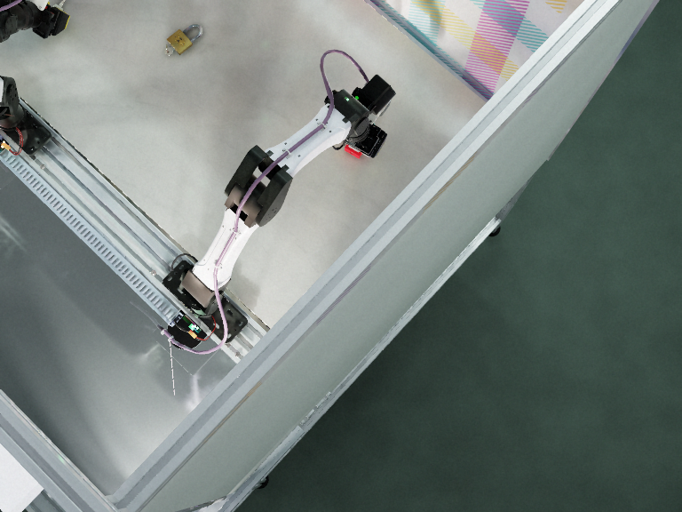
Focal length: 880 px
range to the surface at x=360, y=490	2.5 m
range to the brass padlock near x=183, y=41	2.0 m
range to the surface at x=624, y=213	2.7 m
